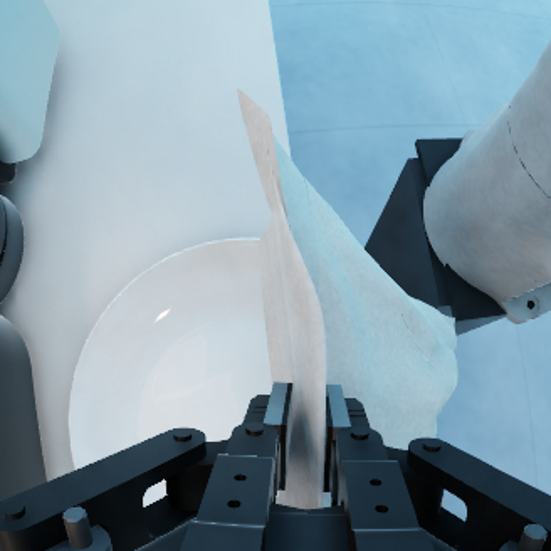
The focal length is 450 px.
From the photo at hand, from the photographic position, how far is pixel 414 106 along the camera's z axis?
136.8 centimetres

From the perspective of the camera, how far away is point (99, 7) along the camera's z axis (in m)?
0.430

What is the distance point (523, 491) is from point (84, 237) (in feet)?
1.164

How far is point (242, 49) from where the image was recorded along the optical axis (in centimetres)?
40.0

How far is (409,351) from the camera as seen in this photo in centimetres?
20.2

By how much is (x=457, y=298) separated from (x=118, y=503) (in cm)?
32.4

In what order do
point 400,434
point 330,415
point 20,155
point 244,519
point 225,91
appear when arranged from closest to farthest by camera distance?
point 244,519 → point 330,415 → point 400,434 → point 20,155 → point 225,91

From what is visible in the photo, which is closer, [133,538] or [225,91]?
[133,538]

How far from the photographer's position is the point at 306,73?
1.411 m

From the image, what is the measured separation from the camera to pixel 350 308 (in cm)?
18.3

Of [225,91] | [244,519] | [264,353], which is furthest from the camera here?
[225,91]

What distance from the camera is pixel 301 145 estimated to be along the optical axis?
4.379 feet

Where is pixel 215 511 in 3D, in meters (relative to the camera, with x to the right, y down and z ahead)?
(-0.011, 0.041, 0.071)

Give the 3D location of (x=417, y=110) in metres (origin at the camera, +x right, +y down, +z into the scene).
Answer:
(0.452, -0.550, 1.365)

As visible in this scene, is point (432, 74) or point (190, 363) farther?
point (432, 74)

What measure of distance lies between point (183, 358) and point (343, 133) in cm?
117.5

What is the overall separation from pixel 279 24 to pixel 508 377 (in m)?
1.403

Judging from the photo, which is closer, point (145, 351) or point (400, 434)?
point (400, 434)

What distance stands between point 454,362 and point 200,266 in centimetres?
18.2

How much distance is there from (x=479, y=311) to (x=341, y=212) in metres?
0.949

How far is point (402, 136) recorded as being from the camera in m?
1.337

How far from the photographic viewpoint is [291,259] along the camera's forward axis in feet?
0.443

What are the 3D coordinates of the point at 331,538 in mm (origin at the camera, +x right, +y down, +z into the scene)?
(10, 47, 71)
